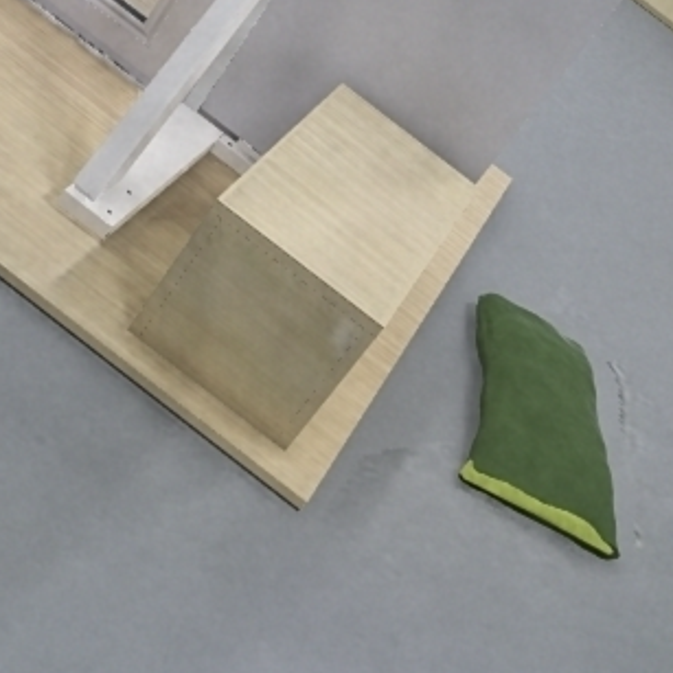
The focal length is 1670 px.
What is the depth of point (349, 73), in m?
2.450
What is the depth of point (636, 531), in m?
2.462
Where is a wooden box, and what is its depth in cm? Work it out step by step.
Position in the image: (334, 185)
Opposite edges: (220, 195), (387, 324)
Apparent size = √((387 − 220)² + (324 − 195)²) = 211 px
Physical size ≈ 25.1 cm
Depth = focal length × physical size ÷ apparent size = 1670 × 25.1 ÷ 211 = 198.7 cm
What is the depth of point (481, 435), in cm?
235.8
